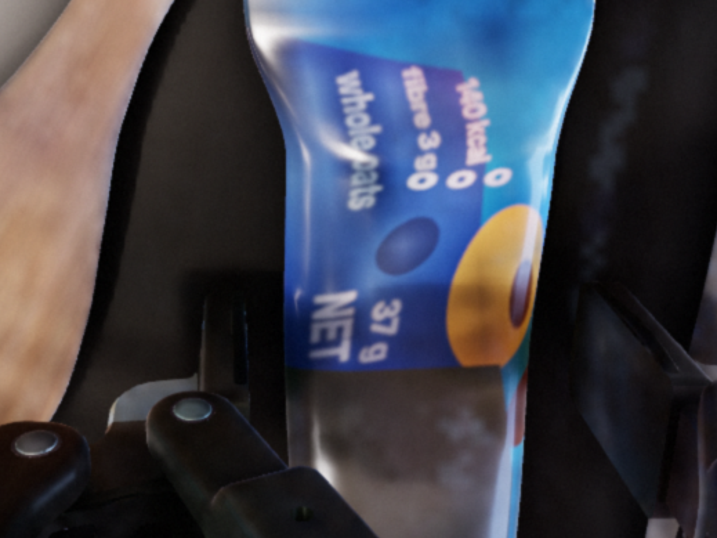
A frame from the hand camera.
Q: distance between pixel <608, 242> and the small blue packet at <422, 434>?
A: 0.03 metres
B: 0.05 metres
B
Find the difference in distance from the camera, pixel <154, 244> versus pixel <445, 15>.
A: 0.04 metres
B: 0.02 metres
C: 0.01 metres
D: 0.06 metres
B
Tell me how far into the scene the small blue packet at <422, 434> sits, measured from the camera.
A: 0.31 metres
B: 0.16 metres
B
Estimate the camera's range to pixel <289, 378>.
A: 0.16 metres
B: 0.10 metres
A
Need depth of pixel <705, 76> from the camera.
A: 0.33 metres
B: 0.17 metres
B
